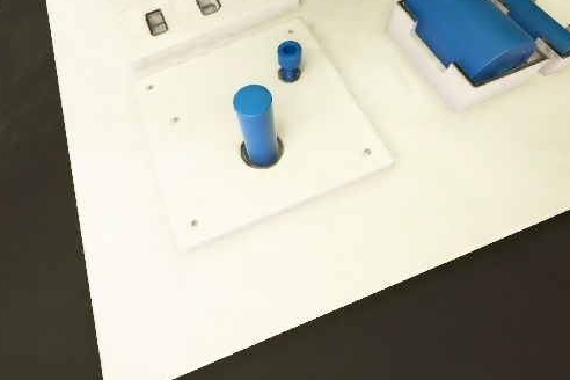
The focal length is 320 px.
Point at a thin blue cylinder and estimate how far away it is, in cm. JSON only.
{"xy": [521, 5], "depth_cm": 17.0}
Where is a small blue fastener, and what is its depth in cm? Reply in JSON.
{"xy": [285, 53], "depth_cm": 16.7}
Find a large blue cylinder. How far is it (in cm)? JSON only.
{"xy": [460, 8], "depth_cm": 15.2}
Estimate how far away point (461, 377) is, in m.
0.127
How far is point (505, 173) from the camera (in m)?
0.150
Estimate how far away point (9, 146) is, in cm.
20.5
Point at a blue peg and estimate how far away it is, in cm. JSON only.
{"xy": [261, 137], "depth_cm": 13.7}
